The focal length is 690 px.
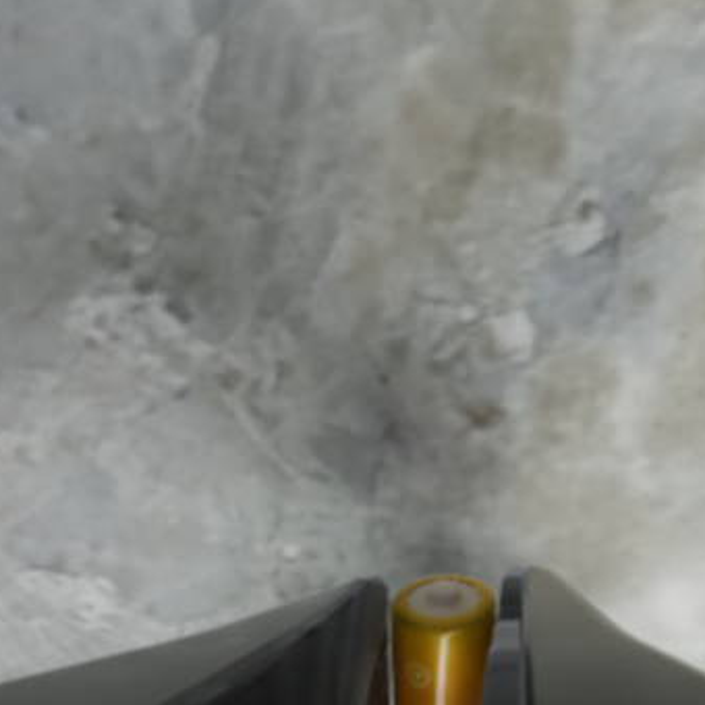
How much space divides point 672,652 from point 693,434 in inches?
1.27

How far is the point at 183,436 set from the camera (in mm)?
104

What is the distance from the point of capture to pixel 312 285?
3.78 inches

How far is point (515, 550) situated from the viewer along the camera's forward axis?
9.4 cm

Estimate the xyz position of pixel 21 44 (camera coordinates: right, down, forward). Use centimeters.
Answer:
(-3.9, -3.9, 10.2)

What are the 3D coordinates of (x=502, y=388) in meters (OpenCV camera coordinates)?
(0.021, 0.005, 0.091)

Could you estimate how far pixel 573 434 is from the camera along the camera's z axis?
3.51 inches

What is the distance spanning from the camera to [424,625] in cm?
6.3

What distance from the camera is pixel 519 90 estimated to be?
0.085 meters

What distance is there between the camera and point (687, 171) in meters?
0.081

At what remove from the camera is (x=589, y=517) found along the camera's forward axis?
90 mm

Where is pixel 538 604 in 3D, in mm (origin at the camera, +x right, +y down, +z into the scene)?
(13, 17, 45)

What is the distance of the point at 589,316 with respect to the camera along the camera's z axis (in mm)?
86
